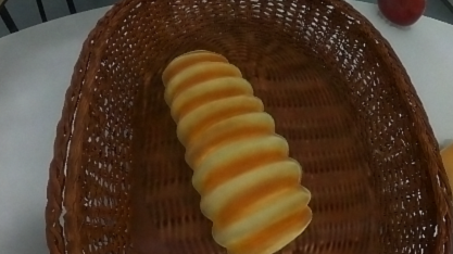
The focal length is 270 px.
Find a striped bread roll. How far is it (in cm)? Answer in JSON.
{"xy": [222, 129], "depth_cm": 15.4}
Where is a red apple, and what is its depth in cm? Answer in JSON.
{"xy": [400, 4], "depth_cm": 25.4}
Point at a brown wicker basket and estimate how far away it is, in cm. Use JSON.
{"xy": [291, 74], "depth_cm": 23.5}
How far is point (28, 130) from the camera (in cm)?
21.5
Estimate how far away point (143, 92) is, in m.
0.223
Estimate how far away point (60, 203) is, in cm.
11.8
